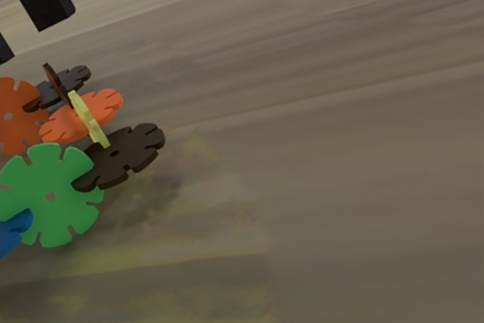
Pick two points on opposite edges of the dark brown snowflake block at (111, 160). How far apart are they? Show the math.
Actual span ≈ 3.2 cm
Edges: (71, 184), (162, 130)
Span in the image = √((162 − 71)² + (184 − 130)²) = 106 px
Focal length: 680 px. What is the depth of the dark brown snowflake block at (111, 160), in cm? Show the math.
Depth = focal length × actual span / span in the image = 680 × 3.2 / 106 = 20.5 cm
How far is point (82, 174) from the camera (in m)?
0.204
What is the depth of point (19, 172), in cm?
19.6
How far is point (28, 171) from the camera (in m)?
0.197
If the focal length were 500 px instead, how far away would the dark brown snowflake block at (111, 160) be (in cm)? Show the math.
Depth = focal length × actual span / span in the image = 500 × 3.2 / 106 = 15.1 cm
